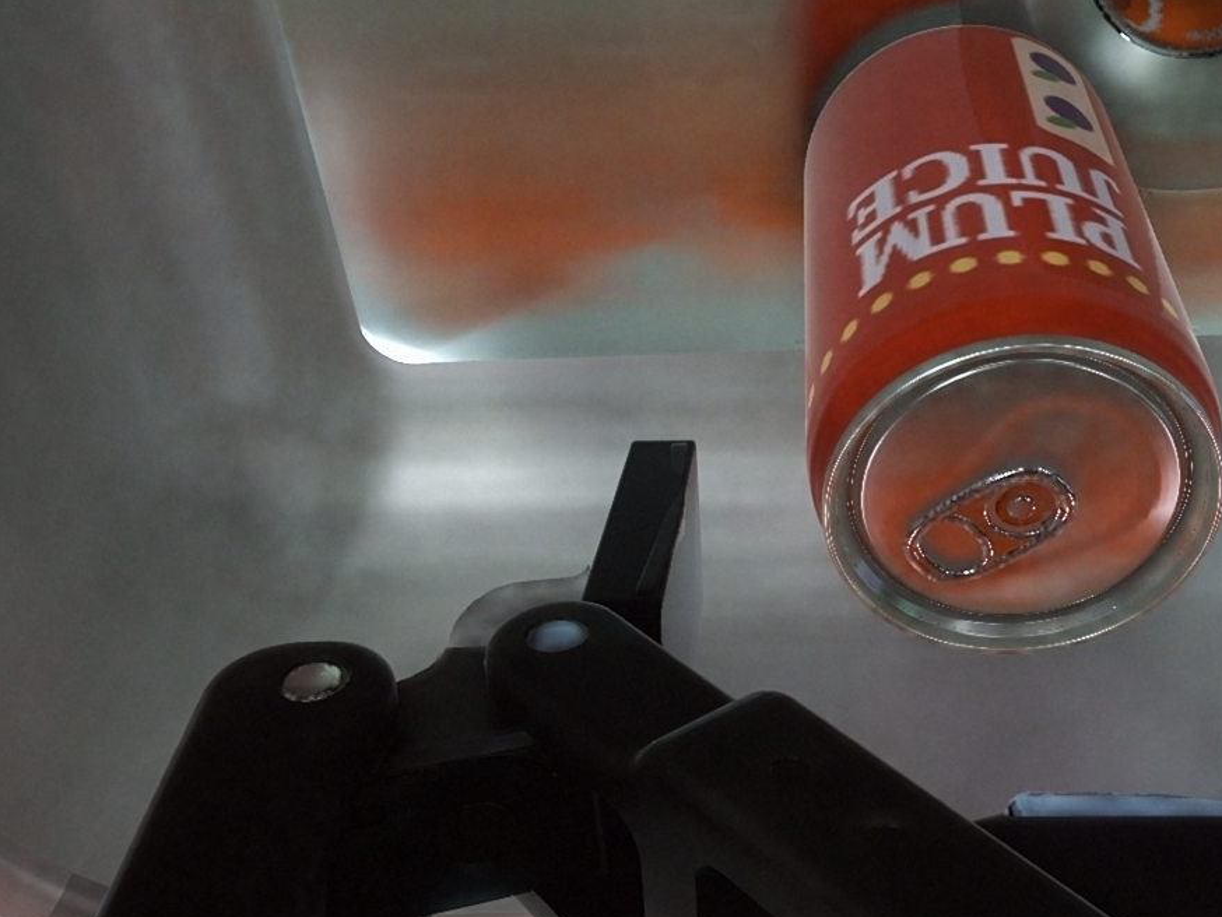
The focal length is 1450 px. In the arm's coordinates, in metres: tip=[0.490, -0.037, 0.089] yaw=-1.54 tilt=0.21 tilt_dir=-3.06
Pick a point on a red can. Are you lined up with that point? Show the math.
Red can: pixel (972, 188)
Going straight down, the gripper lands at: (1050, 407)
Gap right in the image ≈ -0.008 m
Gap up in the image ≈ 0.013 m
Image right, in the arm's axes = (cos(yaw), sin(yaw)) = (cos(-1.54), sin(-1.54)) = (0.031, -1.000)
Image up, in the arm's axes = (-sin(yaw), cos(yaw)) = (1.000, 0.031)
Move = gap right × image right + gap up × image up = -0.008 × (0.031, -1.000) + 0.013 × (1.000, 0.031) = (0.013, 0.008) m
New position = tip + move = (0.490, -0.037) + (0.013, 0.008) = (0.503, -0.029) m
Length of the move = √(0.013² + 0.008²) = 0.015 m
Lined up (within 0.02 m)? 0.015 < 0.02, so yes
